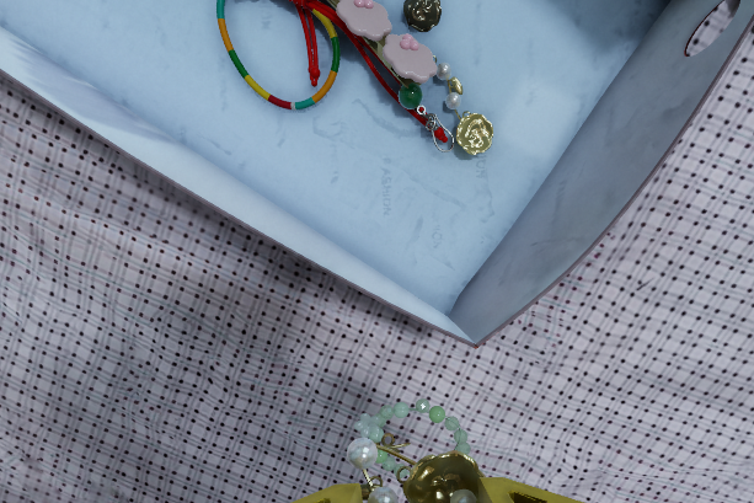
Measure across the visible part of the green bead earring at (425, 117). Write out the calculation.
Actual size: about 3.1 cm
Edges: (404, 86), (448, 152)
Size in the image = sqrt((448 - 404)^2 + (152 - 86)^2) = 79 px
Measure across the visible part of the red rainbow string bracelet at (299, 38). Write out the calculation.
Actual size: about 4.4 cm
Edges: (252, 89), (330, 7)
Size in the image = sqrt((330 - 252)^2 + (89 - 7)^2) = 113 px
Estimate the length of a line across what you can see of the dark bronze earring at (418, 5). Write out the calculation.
Actual size: about 1.5 cm
Edges: (406, 1), (441, 12)
Size in the image = sqrt((441 - 406)^2 + (12 - 1)^2) = 37 px
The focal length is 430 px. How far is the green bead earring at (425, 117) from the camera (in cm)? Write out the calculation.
Distance = focal length * actual size / size in the image = 430 * 3.1 / 79 = 16.9 cm
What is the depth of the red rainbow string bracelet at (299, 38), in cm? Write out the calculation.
Distance = focal length * actual size / size in the image = 430 * 4.4 / 113 = 16.7 cm
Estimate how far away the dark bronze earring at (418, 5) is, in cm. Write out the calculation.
Distance = focal length * actual size / size in the image = 430 * 1.5 / 37 = 17.4 cm
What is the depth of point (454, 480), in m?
0.089
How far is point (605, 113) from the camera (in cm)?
17.6
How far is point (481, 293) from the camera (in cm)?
18.5
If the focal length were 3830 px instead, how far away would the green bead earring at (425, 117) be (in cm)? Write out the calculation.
Distance = focal length * actual size / size in the image = 3830 * 3.1 / 79 = 150.3 cm
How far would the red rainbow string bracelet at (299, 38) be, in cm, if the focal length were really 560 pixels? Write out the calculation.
Distance = focal length * actual size / size in the image = 560 * 4.4 / 113 = 21.8 cm
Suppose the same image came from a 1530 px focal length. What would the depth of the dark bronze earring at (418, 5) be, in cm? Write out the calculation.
Distance = focal length * actual size / size in the image = 1530 * 1.5 / 37 = 62.0 cm
